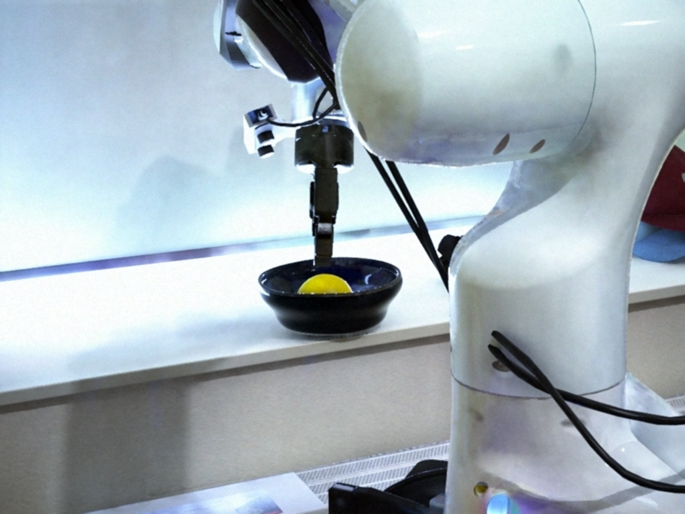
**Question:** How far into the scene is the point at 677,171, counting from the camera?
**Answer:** I'd say 1739 mm.

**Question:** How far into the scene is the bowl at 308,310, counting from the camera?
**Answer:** I'd say 1354 mm.

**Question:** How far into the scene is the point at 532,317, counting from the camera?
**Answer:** I'd say 658 mm.

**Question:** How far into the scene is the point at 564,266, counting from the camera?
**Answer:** I'd say 653 mm.

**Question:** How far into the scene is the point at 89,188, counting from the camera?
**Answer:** I'd say 1631 mm.

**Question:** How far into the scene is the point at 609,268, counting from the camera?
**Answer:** I'd say 664 mm.

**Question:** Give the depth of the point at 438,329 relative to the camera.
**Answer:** Somewhere near 1444 mm.

